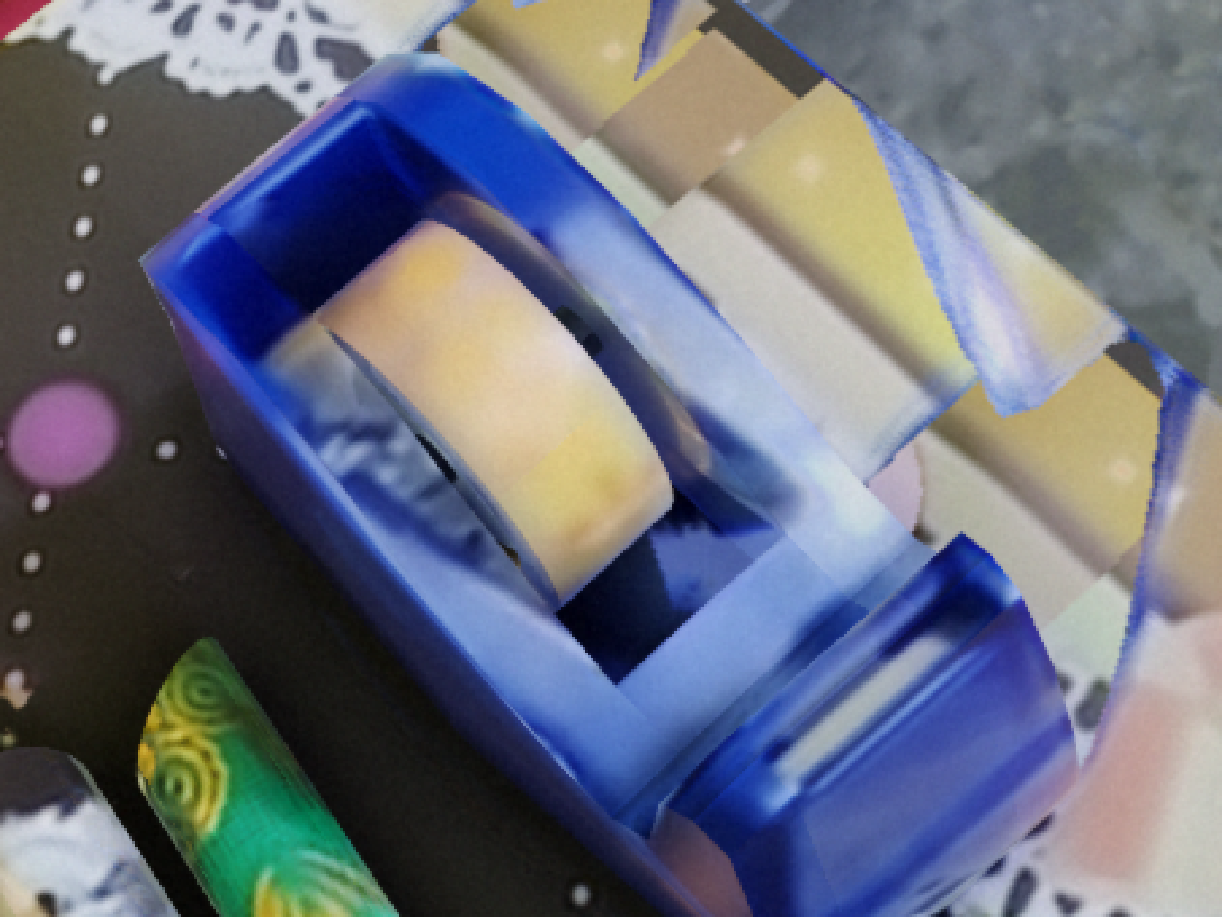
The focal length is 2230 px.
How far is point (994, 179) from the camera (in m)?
0.535
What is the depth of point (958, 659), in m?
0.196
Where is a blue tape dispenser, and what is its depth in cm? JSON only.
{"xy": [926, 724], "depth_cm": 20.0}
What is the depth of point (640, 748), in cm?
21.5
